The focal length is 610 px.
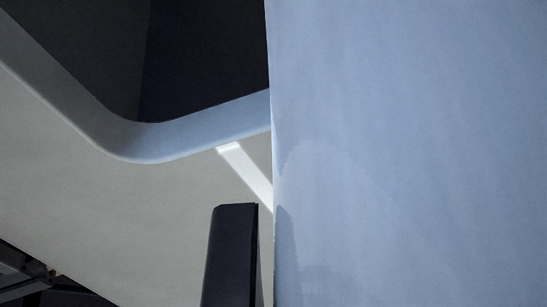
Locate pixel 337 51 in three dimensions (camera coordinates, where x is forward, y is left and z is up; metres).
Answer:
(0.076, -0.008, 0.013)

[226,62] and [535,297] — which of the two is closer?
[535,297]

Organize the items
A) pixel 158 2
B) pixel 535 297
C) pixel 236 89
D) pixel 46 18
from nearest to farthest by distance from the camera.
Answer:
pixel 535 297 → pixel 46 18 → pixel 236 89 → pixel 158 2

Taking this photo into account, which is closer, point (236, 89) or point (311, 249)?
point (311, 249)

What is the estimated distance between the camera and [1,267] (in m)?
0.48

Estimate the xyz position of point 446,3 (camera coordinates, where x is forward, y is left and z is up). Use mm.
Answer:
(66, -19, 16)

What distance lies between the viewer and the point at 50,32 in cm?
22.8

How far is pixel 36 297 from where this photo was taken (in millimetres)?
611

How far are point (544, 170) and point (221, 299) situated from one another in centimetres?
4.0

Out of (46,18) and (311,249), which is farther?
(46,18)

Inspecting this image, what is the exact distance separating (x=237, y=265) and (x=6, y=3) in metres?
0.17

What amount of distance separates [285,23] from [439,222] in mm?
51

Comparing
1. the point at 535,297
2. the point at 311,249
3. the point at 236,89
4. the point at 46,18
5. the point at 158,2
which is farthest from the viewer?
the point at 158,2

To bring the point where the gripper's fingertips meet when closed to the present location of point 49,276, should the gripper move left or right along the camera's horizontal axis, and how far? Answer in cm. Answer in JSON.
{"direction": "left", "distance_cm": 19.1}

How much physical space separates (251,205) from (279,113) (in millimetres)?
14

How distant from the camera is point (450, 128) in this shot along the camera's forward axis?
5.6cm

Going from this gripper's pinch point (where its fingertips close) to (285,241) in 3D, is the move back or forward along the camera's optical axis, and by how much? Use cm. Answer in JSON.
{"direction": "back", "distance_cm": 2.2}

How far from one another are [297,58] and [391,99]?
0.082 feet

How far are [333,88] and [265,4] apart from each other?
4.8 centimetres

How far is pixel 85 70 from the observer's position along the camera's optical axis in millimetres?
242

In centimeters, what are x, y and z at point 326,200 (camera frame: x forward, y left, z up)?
(6.5, -0.6, -0.5)

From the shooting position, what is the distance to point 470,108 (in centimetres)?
5.6

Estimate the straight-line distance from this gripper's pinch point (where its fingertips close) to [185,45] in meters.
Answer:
0.20

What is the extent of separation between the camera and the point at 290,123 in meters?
0.08

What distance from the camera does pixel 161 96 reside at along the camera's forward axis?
271 millimetres

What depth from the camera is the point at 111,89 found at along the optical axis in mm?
257

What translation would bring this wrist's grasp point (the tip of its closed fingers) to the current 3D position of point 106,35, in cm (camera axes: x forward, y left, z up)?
(16.9, 7.6, 6.6)
